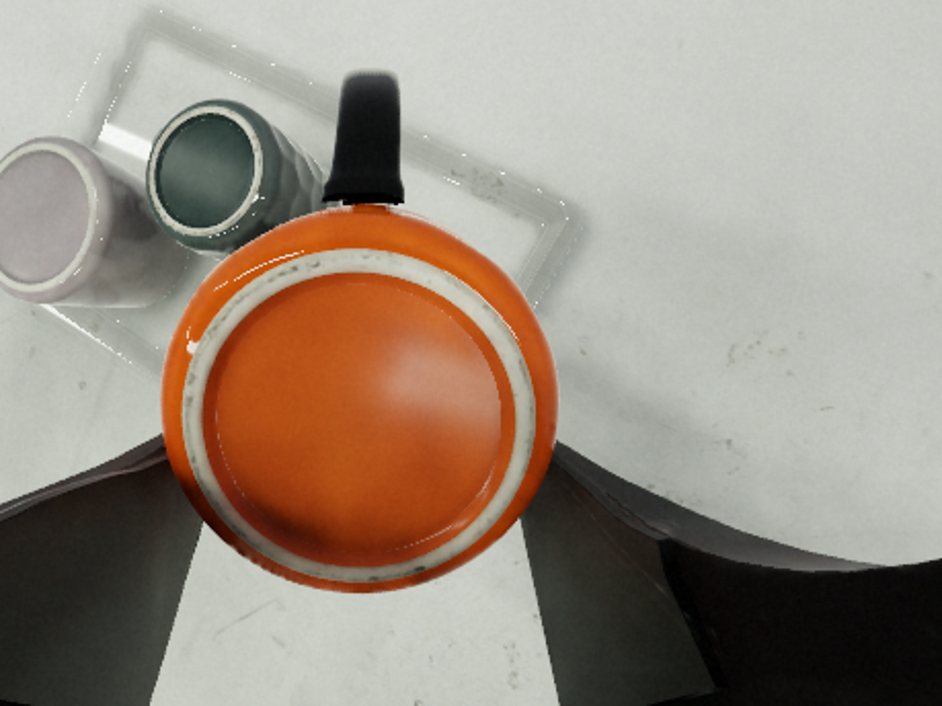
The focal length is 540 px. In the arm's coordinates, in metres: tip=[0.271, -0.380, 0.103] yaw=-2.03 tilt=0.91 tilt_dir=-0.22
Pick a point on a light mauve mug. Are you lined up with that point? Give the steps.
Light mauve mug: at (83, 210)
Spot straight below the gripper: (465, 391)
Error right in the picture ≈ -0.217 m
Error up in the picture ≈ 0.106 m
Picture right, in the arm's axes = (cos(yaw), sin(yaw)) = (cos(-2.03), sin(-2.03)) = (-0.443, -0.896)
Picture up, in the arm's axes = (-sin(yaw), cos(yaw)) = (0.896, -0.443)
Move = error right * picture right + error up * picture up = -0.217 * (-0.443, -0.896) + 0.106 * (0.896, -0.443) = (0.191, 0.147) m
New position = tip + move = (0.271, -0.380) + (0.191, 0.147) = (0.462, -0.233) m
Length of the move = sqrt(0.191^2 + 0.147^2) = 0.241 m
Lined up (within 0.02 m)? 0.241 >= 0.02, so no
